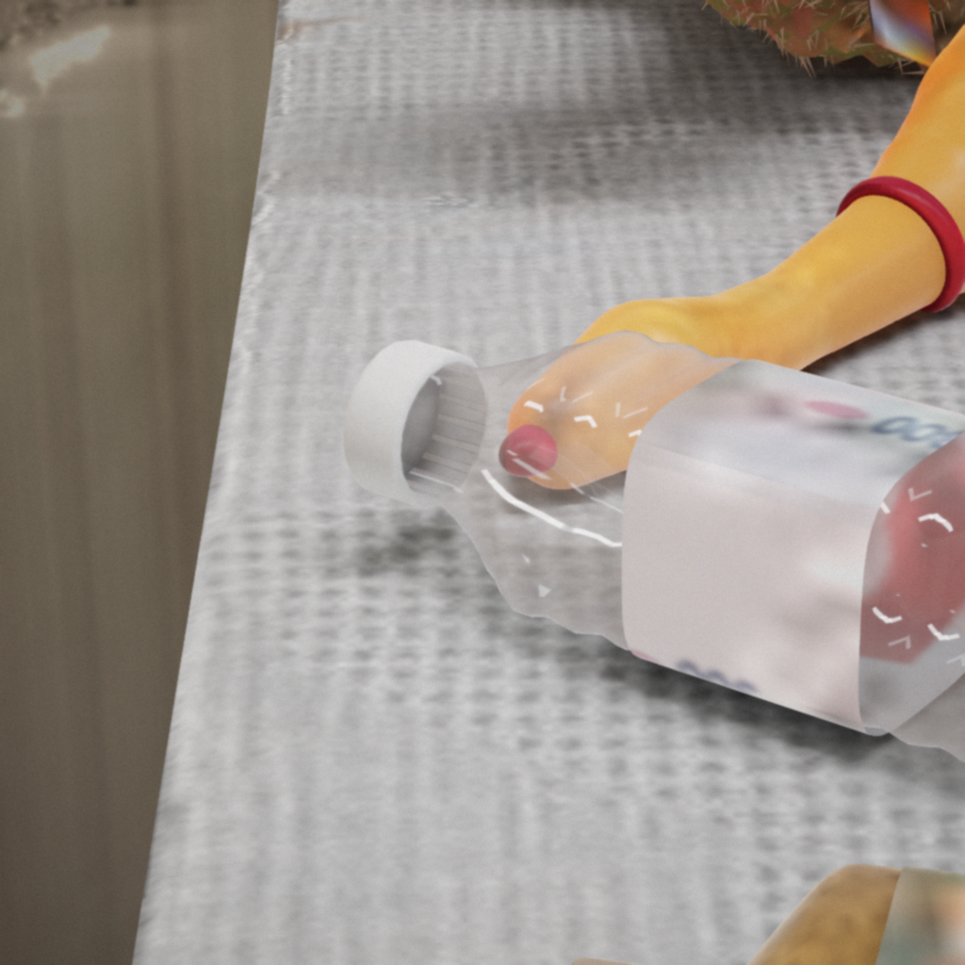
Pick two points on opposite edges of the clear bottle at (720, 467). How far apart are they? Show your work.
Real size ~ 5.6 cm
Edges: (663, 666), (751, 359)
Size in the image = sqrt((751 - 663)**2 + (666 - 359)**2) = 319 px
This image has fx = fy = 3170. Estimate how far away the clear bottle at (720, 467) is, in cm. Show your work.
Depth = focal length * real size / size in the image = 3170 * 5.6 / 319 = 55.6 cm
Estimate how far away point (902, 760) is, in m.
0.53
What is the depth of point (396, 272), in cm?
73.9
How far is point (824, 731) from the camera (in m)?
0.54
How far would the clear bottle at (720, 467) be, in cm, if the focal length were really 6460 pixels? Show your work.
Depth = focal length * real size / size in the image = 6460 * 5.6 / 319 = 113.4 cm
